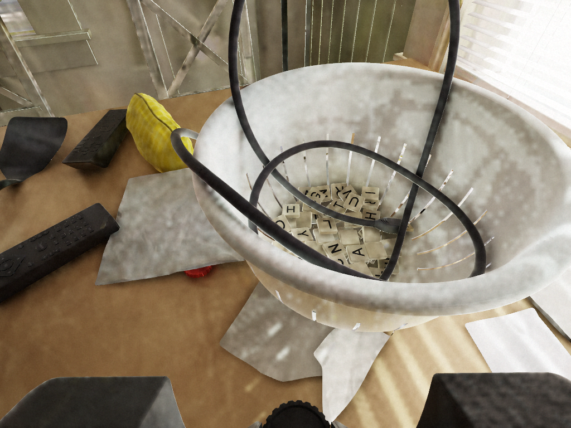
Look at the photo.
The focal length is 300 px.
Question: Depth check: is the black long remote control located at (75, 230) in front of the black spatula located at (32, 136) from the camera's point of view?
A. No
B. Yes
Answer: B

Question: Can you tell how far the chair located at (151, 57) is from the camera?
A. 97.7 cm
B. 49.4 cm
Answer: A

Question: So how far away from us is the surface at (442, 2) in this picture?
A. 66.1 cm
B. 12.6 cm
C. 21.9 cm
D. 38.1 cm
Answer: A

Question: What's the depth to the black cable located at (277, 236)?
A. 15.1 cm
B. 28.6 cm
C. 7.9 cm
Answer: A

